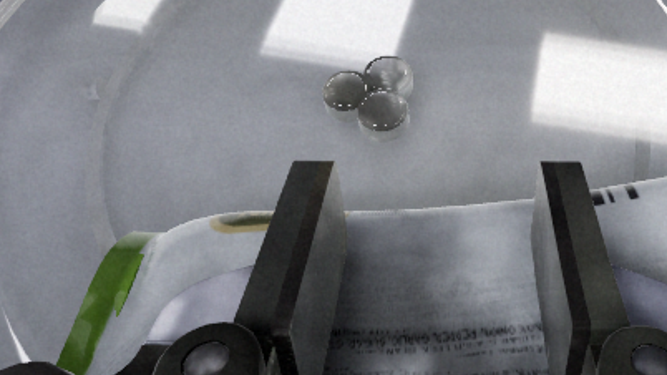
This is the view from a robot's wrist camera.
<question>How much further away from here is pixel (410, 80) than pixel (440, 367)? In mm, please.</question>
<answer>82 millimeters</answer>
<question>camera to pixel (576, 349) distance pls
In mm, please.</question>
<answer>70 millimeters</answer>
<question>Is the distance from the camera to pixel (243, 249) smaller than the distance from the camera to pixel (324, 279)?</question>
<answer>no</answer>
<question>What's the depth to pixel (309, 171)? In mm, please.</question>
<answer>101 millimeters</answer>
